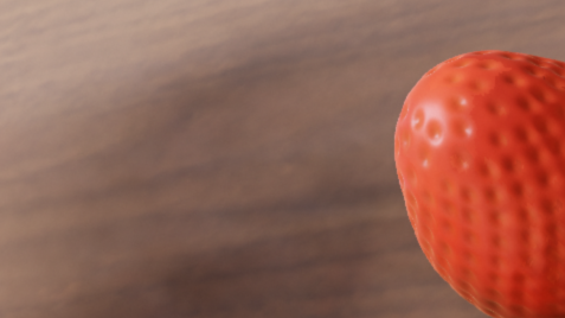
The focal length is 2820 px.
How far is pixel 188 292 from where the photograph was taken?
0.535 metres

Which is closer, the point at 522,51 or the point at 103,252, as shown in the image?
the point at 522,51

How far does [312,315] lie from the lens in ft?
1.661

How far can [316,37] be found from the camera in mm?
555

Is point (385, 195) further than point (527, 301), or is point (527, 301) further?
point (385, 195)

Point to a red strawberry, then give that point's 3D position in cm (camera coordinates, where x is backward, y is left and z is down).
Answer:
(526, 198), at (-43.7, -3.8, 0.6)

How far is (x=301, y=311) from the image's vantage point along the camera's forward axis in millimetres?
509

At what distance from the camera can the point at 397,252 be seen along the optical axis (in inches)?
19.70

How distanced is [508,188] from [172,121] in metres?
0.149

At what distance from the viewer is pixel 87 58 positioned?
23.98 inches

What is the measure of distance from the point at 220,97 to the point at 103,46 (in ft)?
0.166

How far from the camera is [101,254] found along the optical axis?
0.562 meters

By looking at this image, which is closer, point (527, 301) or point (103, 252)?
point (527, 301)

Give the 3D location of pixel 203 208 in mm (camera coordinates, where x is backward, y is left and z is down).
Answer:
(-548, 15, 10)

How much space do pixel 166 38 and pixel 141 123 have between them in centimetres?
2.2

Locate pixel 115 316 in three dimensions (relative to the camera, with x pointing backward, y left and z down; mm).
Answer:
(-547, 32, 30)

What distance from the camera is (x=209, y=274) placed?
21.03 inches
